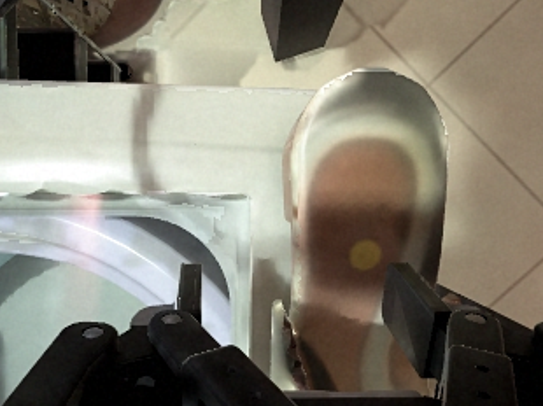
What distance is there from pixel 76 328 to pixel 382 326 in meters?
0.148

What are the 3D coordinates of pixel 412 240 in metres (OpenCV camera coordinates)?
(0.058, 0.017, 0.209)

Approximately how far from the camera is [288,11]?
0.845m

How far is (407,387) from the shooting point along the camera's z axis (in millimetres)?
233

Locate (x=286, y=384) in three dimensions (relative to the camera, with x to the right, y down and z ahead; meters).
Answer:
(0.006, 0.076, 0.199)

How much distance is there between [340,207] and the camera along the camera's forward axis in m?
0.203

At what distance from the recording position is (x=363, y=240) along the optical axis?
206mm

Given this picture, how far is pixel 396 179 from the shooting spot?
0.204 m

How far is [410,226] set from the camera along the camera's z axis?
0.681ft

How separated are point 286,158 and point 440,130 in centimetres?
6.7

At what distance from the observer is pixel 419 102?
7.98 inches

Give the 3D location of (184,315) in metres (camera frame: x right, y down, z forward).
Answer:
(-0.022, 0.029, 0.118)

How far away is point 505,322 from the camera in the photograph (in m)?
0.562

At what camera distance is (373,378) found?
9.02 inches
